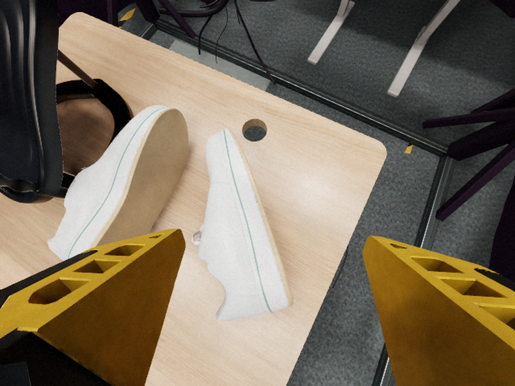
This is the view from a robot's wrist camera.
With the gripper as reference, the white sneaker at [251, 282] sits to the left.
Centering the tool tip on the spot at [219, 80] calls for a sideways translation of 12.2 cm to the left.
The distance separating the spot at [148, 179] from the fingertips is 24.7 cm.
The axial distance from the jaws to the white sneaker at [251, 282] is 5.6 cm.
The spot at [241, 212] is located 13.3 cm from the end effector's fingertips.
